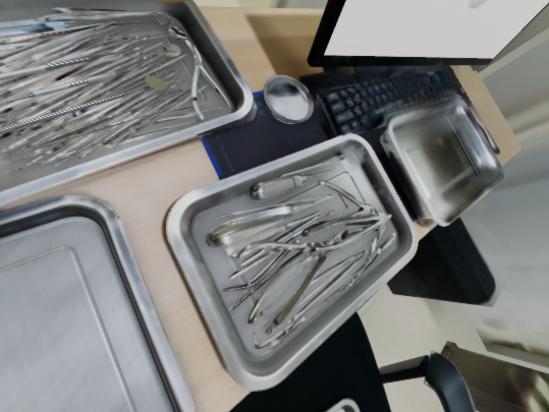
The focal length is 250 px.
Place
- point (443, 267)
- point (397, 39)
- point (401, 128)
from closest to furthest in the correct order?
point (397, 39), point (401, 128), point (443, 267)

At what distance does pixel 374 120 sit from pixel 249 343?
37.9cm

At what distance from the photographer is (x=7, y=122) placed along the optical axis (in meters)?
0.256

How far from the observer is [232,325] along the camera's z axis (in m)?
0.289

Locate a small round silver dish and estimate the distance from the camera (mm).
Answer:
(298, 107), 377 mm

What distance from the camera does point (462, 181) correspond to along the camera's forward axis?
18.88 inches

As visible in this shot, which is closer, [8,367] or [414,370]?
[8,367]

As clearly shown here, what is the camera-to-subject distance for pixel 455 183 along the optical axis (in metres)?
0.470

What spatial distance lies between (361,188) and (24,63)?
426mm

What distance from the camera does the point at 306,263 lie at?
1.060 ft

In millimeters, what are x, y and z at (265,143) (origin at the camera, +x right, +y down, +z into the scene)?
(-7, -92, 347)

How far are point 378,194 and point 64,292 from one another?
1.294 ft

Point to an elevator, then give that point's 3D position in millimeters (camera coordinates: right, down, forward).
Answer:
(269, 185), at (-1, -29, 311)

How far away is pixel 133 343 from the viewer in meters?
0.260

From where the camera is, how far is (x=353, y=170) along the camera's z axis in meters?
0.388

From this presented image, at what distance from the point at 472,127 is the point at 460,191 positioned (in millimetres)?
159

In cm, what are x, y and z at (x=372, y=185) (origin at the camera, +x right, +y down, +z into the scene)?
(17.0, -3.7, 39.2)

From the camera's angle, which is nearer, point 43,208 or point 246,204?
point 43,208

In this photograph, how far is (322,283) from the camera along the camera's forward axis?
32.7 centimetres
